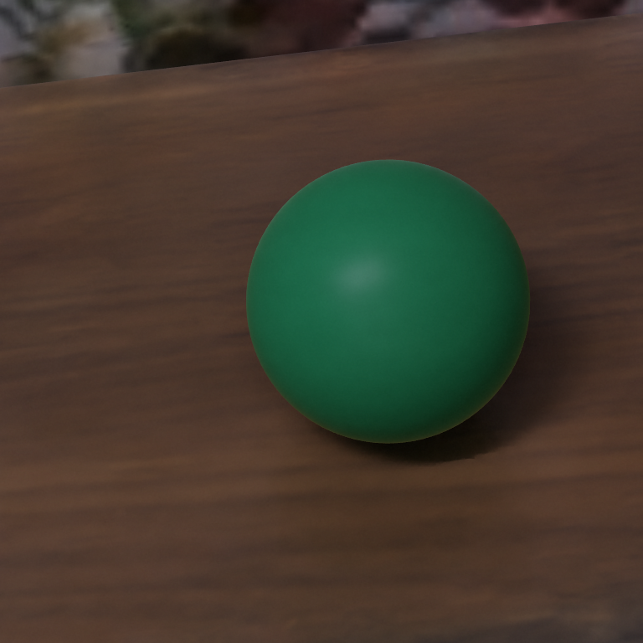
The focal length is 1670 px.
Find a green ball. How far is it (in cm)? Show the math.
Position in the image: (363, 308)
Endpoints: (246, 301), (529, 301)
Apparent span = 529 - 246 = 283 px
Physical span ≈ 7.0 cm
Distance = focal length * physical span / apparent span = 1670 * 7.0 / 283 = 41.3 cm
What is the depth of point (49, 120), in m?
0.55
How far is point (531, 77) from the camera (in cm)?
55.7
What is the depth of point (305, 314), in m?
0.40
